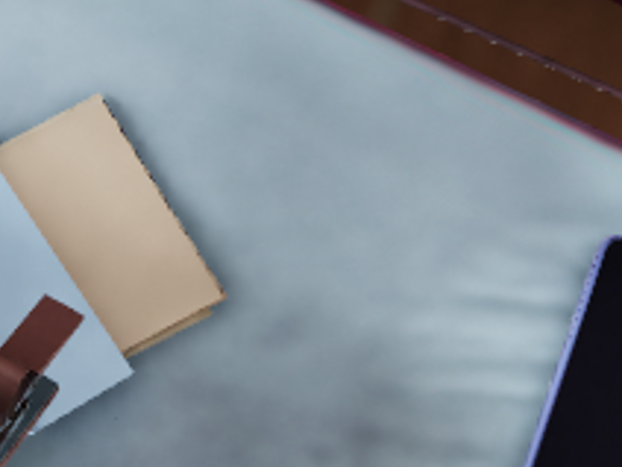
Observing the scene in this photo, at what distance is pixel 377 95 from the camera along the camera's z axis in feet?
5.179

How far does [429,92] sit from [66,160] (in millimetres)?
188

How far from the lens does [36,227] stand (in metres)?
1.526

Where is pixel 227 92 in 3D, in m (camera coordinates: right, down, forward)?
(-0.042, -0.071, 1.574)

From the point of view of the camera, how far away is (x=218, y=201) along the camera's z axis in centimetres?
155.4

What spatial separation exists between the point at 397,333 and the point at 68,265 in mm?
164

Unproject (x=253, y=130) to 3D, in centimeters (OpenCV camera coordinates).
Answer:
(-2.9, -5.1, 156.8)

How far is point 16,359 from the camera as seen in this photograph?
1372mm

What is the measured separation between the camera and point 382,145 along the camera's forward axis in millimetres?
1570

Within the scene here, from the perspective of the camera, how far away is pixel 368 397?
152.4 cm

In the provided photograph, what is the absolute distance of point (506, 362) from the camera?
1.532 meters

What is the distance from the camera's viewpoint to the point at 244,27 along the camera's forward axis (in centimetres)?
158.6

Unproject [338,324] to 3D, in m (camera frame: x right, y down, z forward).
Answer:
(0.014, 0.045, 1.536)

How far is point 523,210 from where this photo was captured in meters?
1.561
